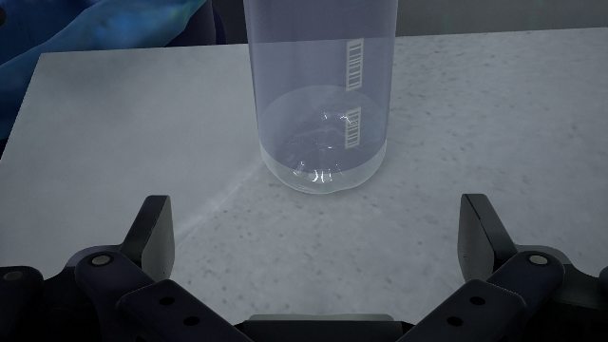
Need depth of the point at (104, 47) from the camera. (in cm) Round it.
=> 55cm
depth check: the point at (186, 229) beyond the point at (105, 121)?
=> no
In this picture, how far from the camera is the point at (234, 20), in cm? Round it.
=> 110cm
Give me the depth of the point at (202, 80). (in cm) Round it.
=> 44cm
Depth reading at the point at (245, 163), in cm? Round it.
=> 39cm
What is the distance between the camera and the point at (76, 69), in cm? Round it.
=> 46cm
